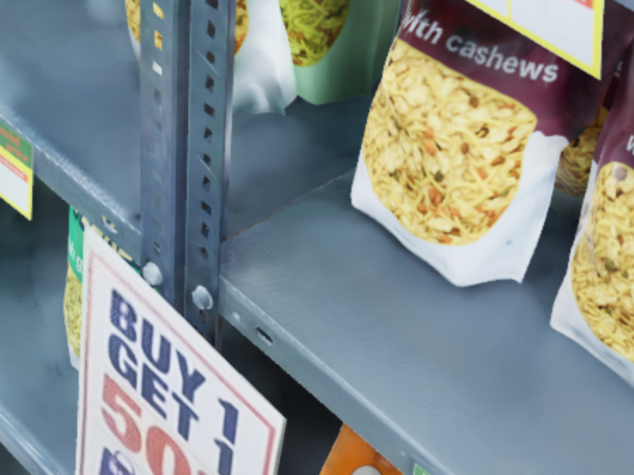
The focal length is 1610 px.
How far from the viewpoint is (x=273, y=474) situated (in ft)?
3.519

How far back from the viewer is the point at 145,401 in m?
1.174

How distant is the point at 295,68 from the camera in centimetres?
119.1

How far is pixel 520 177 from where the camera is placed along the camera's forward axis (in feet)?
3.223

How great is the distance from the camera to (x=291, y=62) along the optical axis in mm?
1190

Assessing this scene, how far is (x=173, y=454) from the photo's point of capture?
3.860 feet

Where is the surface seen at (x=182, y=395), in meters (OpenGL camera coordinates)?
(-0.094, -0.110, -1.125)

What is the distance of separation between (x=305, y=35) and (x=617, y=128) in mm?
304

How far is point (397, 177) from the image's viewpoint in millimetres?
1030

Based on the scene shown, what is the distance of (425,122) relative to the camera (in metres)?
0.997

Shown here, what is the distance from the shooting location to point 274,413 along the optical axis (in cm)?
103.5

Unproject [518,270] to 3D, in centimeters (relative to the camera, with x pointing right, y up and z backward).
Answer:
(12.9, -2.1, -104.2)

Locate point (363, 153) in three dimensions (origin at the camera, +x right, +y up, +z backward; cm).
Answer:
(3.0, 5.5, -106.0)

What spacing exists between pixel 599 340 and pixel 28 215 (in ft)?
1.476
